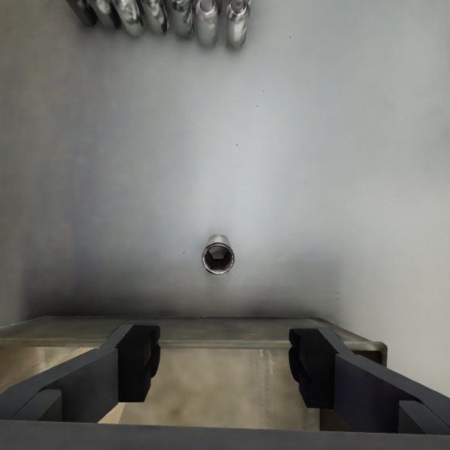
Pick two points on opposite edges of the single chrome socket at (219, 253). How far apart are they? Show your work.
Physical size ~ 1.7 cm
Edges: (201, 260), (231, 249)
Apparent size = sqrt((231 - 201)**2 + (260 - 249)**2) = 32 px
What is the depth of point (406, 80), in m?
0.144
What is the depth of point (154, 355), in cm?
7.6
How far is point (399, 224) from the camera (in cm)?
14.9
